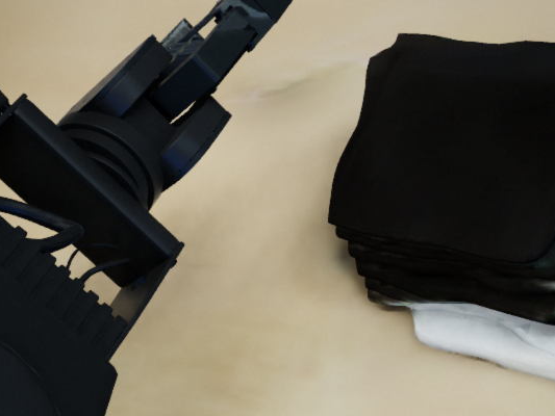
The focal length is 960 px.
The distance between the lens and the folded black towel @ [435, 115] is sixty-six centimetres.
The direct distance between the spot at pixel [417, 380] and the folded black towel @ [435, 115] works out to eighteen centimetres.
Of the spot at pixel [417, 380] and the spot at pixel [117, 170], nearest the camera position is the spot at pixel [117, 170].
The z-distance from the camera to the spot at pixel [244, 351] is seventy centimetres.
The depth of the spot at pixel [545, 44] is sixty-six centimetres.
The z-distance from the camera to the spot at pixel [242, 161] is eighty-two centimetres.
